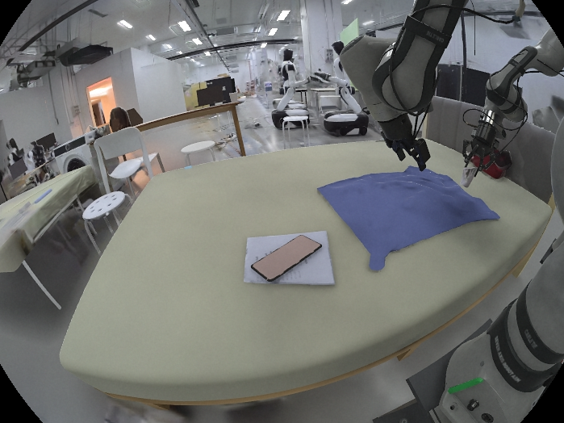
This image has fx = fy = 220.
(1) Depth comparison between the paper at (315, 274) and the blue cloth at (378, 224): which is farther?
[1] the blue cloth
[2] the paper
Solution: [1] the blue cloth
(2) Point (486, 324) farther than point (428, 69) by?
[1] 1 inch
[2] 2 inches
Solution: [2] 2 inches
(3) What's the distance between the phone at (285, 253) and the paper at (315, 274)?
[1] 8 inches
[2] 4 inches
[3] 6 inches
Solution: [2] 4 inches
